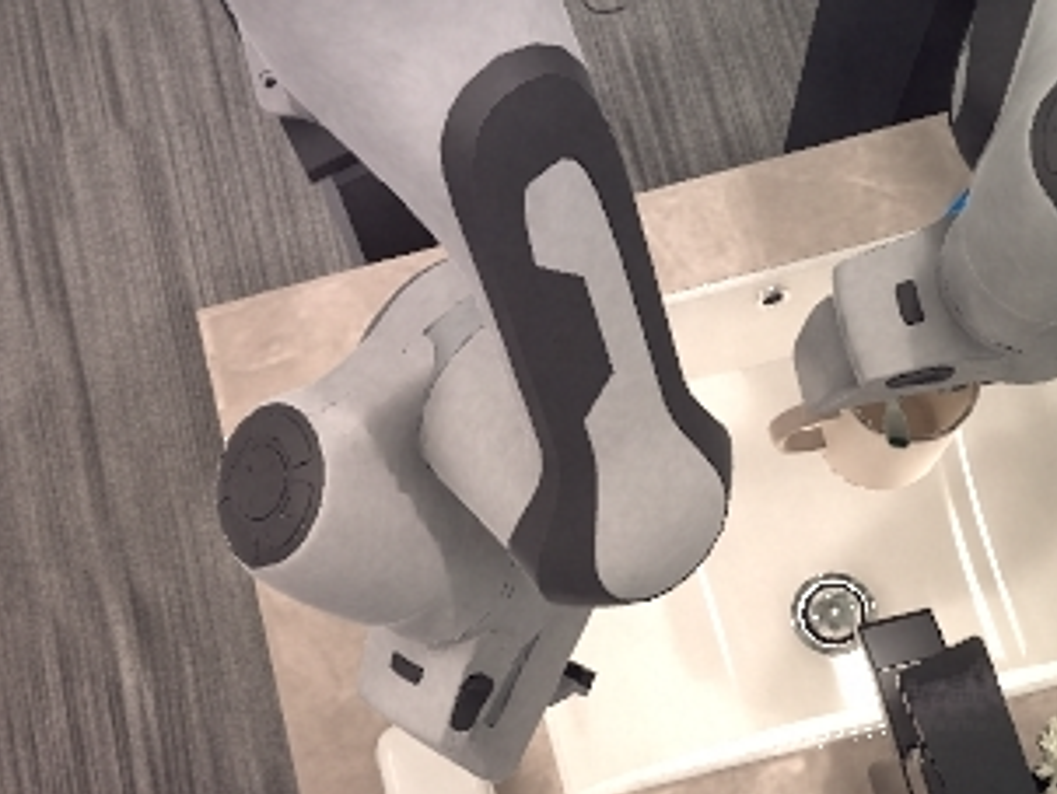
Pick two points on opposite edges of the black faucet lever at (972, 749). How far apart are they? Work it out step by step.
Real size ≈ 4.6 cm
Edges: (934, 766), (1014, 731)
Size in the image = sqrt((1014 - 934)^2 + (766 - 731)^2) = 87 px
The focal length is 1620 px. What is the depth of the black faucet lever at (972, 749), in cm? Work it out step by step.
Depth = focal length * real size / size in the image = 1620 * 4.6 / 87 = 85.7 cm
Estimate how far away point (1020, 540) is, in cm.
115.1
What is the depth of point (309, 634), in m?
1.077
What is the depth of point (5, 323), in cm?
201.9
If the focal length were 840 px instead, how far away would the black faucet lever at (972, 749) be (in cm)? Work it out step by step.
Depth = focal length * real size / size in the image = 840 * 4.6 / 87 = 44.4 cm
